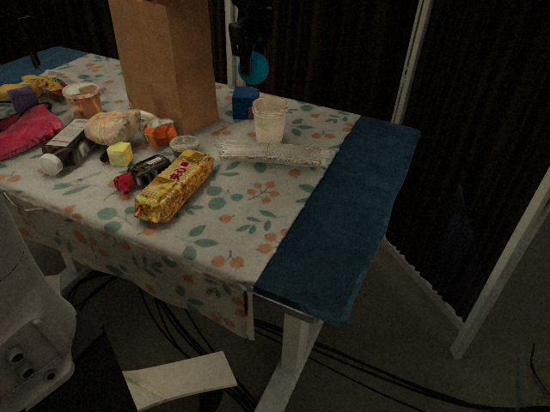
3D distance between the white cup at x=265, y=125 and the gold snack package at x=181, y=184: 23.7 cm
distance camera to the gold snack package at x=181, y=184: 69.2 cm
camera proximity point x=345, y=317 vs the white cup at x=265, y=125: Point x=345, y=317
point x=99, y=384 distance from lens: 55.8 cm
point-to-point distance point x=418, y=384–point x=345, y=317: 83.4 cm
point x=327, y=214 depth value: 70.6 cm
